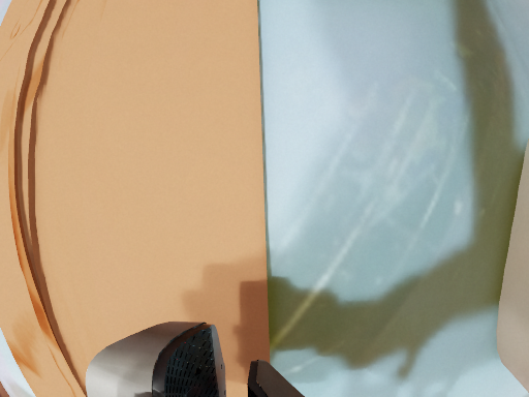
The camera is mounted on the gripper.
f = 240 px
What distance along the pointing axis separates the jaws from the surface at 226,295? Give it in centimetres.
1.3 cm

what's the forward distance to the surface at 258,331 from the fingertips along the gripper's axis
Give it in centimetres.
1.4 cm

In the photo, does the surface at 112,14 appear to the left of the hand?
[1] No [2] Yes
2

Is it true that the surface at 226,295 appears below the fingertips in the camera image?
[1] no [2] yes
1

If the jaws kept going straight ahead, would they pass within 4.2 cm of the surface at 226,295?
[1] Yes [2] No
1

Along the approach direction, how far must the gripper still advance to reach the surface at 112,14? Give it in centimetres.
0.8 cm

